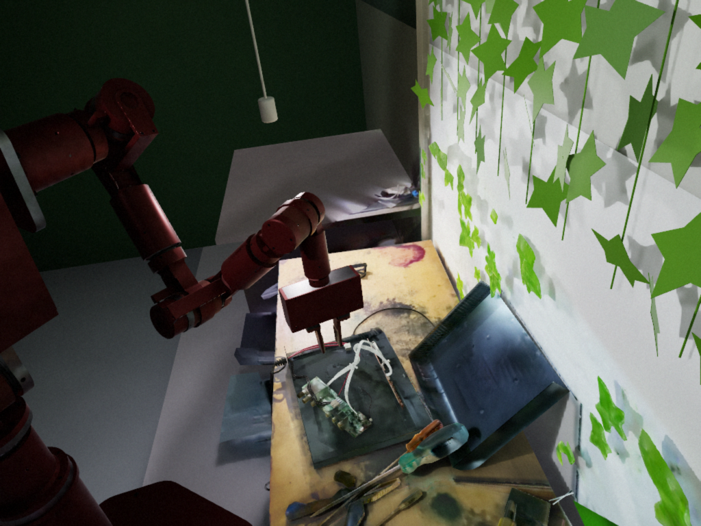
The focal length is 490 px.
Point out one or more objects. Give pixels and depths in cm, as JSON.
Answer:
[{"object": "blue handle pliers", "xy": [365, 496], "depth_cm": 74.0}, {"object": "green circuit board", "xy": [345, 418], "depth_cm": 83.2}, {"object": "green handle screwdriver", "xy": [458, 432], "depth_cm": 76.4}]

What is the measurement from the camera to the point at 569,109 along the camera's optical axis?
1.926 feet

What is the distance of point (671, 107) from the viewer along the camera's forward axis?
16.76 inches

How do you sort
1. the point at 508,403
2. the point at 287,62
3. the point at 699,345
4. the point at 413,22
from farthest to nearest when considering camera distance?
the point at 287,62
the point at 413,22
the point at 508,403
the point at 699,345

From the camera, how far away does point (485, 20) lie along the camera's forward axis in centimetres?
79.4

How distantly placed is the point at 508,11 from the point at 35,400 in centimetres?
226.4

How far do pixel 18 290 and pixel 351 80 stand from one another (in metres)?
2.194

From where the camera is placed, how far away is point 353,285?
2.863 feet

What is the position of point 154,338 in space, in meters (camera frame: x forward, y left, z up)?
(2.293, 0.924, -0.356)

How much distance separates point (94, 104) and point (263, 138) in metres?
1.960

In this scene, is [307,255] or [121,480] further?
[121,480]

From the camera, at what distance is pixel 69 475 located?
2.818 feet

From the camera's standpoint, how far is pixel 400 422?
84.9 cm

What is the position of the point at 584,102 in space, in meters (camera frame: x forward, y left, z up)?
(0.536, -0.258, 0.177)

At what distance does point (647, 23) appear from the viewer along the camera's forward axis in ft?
1.288

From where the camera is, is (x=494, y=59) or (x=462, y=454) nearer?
(x=494, y=59)

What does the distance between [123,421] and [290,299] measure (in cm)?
142.3

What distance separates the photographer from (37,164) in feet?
2.280
